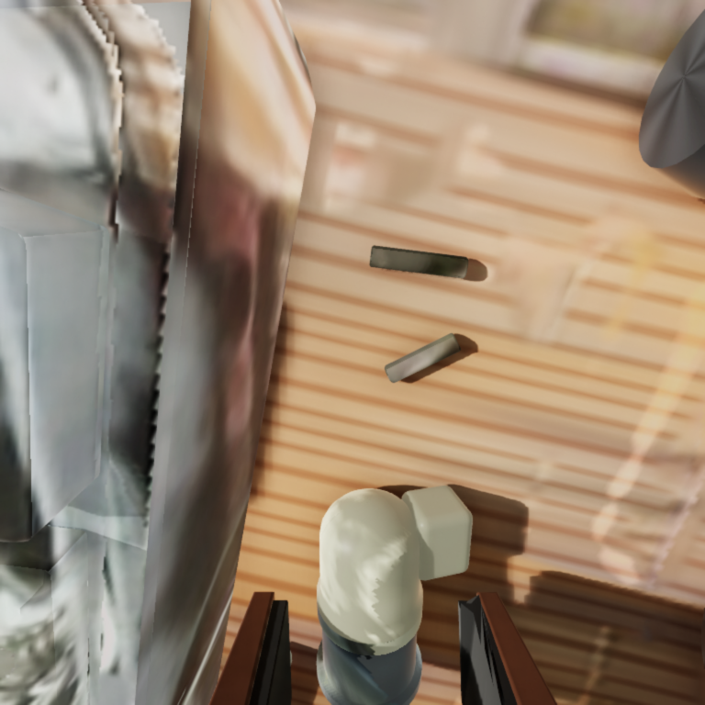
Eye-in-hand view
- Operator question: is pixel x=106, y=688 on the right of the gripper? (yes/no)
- no
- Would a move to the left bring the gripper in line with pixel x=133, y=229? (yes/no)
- yes
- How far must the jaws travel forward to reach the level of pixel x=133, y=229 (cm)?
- about 1.0 centimetres
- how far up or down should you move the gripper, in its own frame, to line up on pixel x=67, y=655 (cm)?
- down: 1.7 centimetres
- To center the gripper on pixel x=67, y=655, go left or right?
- left
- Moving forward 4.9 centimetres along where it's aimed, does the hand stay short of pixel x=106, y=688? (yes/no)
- no
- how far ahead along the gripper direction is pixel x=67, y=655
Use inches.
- about 0.6 inches
